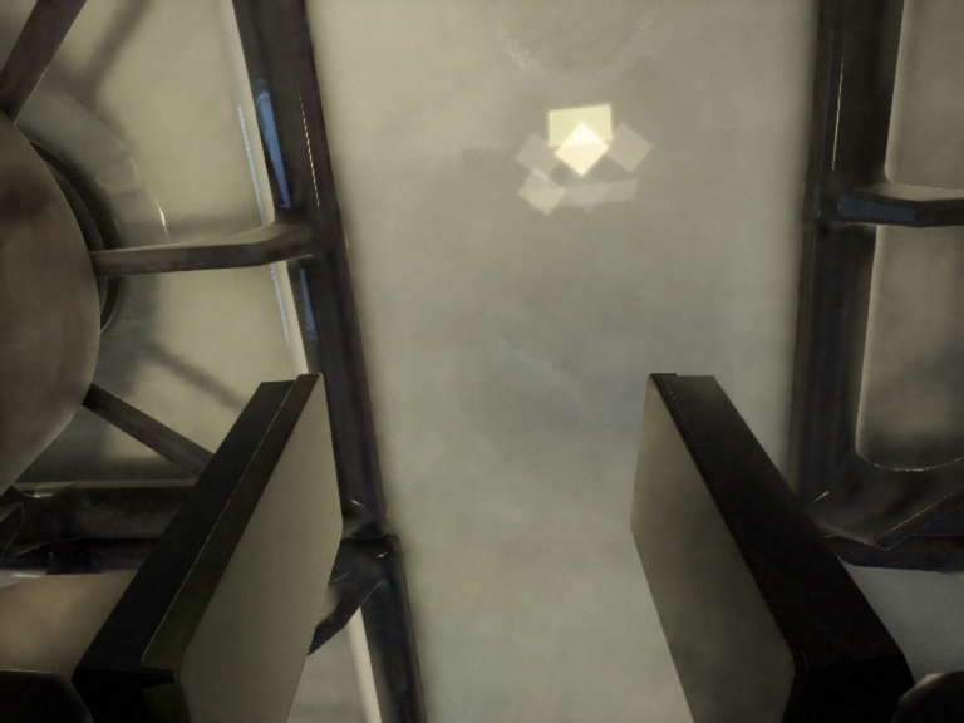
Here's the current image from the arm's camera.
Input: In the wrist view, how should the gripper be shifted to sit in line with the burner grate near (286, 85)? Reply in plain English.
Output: 5.6 cm to the left and 3.0 cm up, then it's aligned.
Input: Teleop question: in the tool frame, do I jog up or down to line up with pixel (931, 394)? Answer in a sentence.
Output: In the tool frame, the vertical direction toward pixel (931, 394) is down.
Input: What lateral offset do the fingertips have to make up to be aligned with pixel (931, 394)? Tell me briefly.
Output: For pixel (931, 394): 16.0 cm to the right.
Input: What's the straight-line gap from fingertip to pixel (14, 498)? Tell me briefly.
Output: About 23.5 cm.
